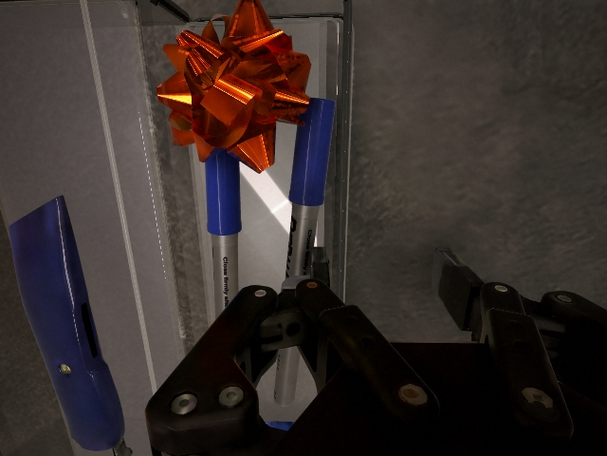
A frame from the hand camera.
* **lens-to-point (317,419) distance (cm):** 7.1
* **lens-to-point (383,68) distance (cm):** 15.6
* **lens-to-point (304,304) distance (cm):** 11.2
